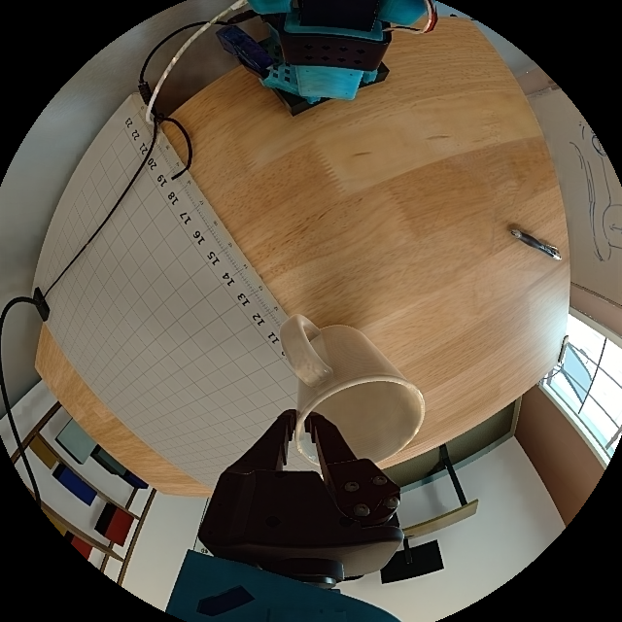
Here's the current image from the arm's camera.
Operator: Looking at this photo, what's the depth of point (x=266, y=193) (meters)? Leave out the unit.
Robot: 0.183
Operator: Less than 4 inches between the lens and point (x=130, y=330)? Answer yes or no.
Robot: no
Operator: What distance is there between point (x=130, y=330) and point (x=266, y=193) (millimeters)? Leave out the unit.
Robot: 244
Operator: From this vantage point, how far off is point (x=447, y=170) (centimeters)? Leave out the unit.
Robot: 16.7
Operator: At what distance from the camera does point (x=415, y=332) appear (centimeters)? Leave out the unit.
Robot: 23.7
